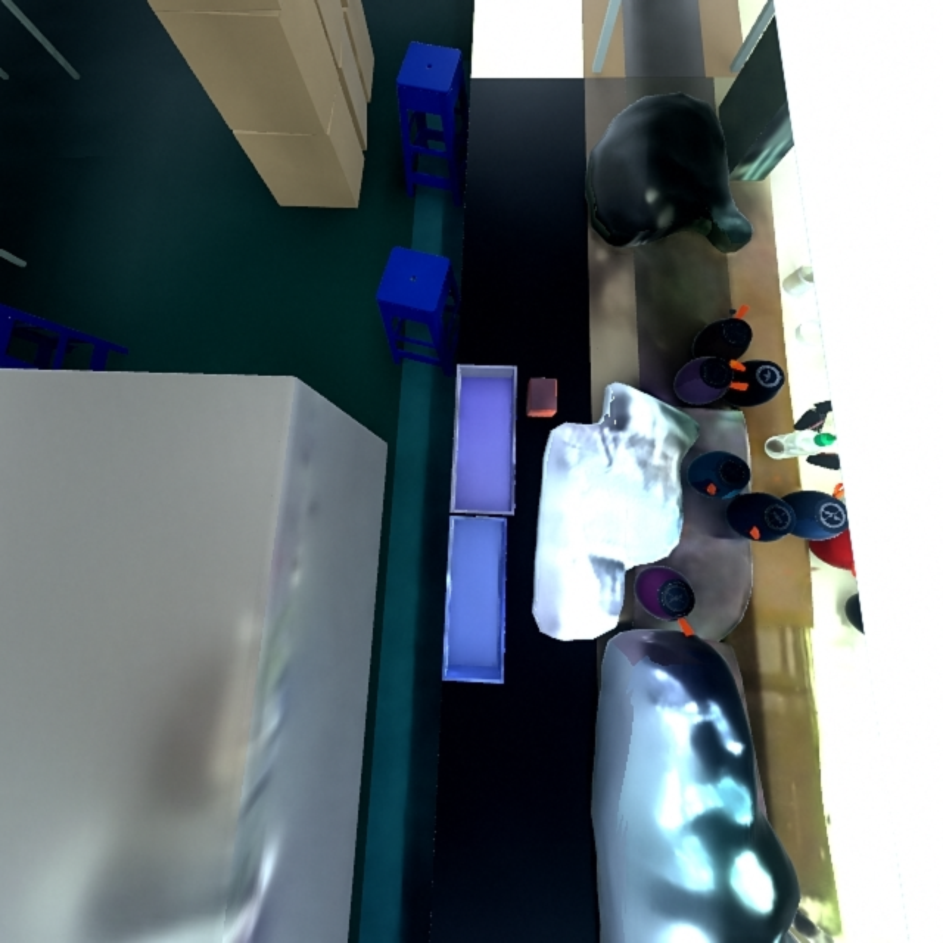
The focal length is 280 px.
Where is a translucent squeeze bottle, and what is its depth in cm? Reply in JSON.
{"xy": [793, 445], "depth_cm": 72.8}
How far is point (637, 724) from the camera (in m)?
0.56
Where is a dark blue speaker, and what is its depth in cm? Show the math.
Pixel: (721, 475)
Edge pixels: (719, 450), (719, 497)
Span in pixels = 497 - 450 = 47 px
Physical span ≈ 12.4 cm
Distance from the camera = focal length · physical span / span in pixels = 280 · 12.4 / 47 = 73.9 cm
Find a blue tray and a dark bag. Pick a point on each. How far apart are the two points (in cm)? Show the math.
Blue tray: at (484, 559), depth ≈ 79.0 cm
Dark bag: at (643, 183), depth ≈ 86.3 cm
Difference in the image plane ≈ 125.8 cm
Depth difference = 86.3 - 79.0 = 7.3 cm
Distance = √(difference in the image plane² + depth difference²) = √(125.8² + 7.3²) = 126.0 cm
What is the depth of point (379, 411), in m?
1.79
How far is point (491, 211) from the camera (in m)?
0.95
